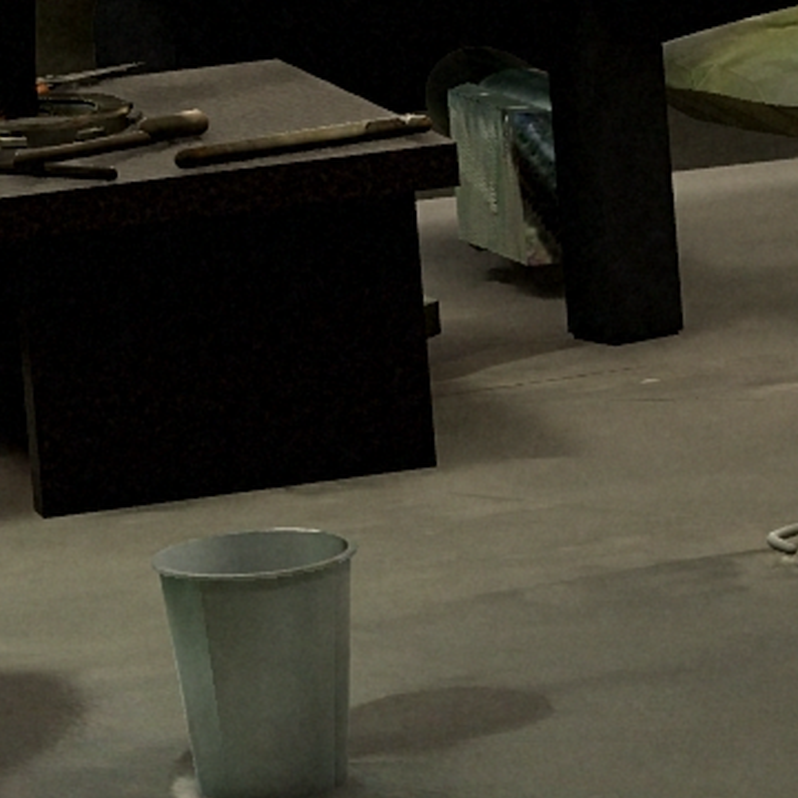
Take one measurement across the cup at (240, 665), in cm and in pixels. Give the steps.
Physical span ~ 8.0 cm
Edges: (175, 665), (349, 665)
Span in the image = 349 - 175 = 174 px
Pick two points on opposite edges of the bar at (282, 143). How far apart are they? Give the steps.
Physical span ~ 15.1 cm
Edges: (173, 160), (432, 121)
Span in the image = sqrt((432 - 173)**2 + (160 - 121)**2) = 262 px
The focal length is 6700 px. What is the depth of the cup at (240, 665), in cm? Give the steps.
Distance = focal length * physical span / span in the image = 6700 * 8.0 / 174 = 308.0 cm
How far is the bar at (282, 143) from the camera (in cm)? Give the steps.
Distance = focal length * physical span / span in the image = 6700 * 15.1 / 262 = 386.1 cm
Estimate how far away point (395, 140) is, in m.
3.79
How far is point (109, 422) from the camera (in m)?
3.77
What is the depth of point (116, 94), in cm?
406.2
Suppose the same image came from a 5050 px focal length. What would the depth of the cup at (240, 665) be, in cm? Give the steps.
Distance = focal length * physical span / span in the image = 5050 * 8.0 / 174 = 232.2 cm
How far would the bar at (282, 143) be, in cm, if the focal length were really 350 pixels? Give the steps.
Distance = focal length * physical span / span in the image = 350 * 15.1 / 262 = 20.2 cm
